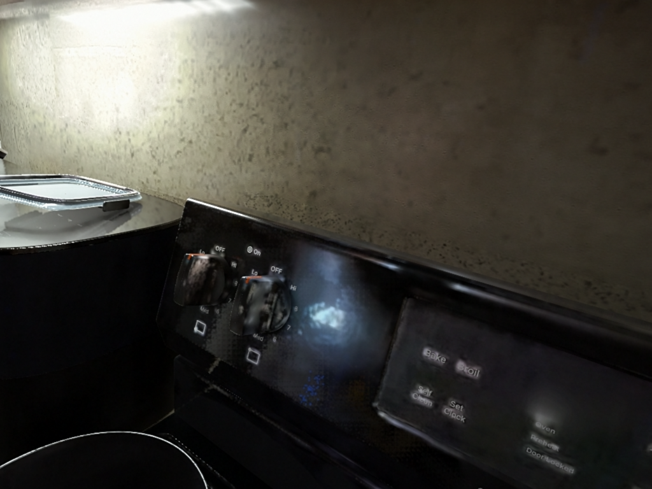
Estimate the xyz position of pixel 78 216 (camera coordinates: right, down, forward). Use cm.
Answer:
(-30.2, -3.5, 43.4)

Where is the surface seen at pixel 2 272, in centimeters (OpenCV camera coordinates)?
(-29.8, 2.6, 32.8)

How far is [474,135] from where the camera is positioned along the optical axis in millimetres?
326

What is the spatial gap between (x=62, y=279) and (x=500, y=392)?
0.403 m

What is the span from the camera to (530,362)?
0.229m

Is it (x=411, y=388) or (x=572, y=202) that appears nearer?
(x=411, y=388)

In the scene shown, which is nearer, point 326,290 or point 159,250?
point 326,290

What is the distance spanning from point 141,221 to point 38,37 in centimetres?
59.2

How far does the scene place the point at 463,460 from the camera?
24.1 centimetres

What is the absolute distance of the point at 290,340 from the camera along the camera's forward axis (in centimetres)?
31.4

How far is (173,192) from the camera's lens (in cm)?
57.4

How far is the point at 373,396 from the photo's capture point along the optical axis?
274 millimetres

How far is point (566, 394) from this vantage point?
0.719 ft

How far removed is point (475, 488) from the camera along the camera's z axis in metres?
0.236

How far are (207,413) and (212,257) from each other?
0.200 meters

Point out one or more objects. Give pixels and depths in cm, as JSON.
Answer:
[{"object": "clear lunch box lid", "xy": [105, 198], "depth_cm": 43.9}]

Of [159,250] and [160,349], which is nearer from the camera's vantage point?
[159,250]

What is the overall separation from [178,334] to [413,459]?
26.0 cm
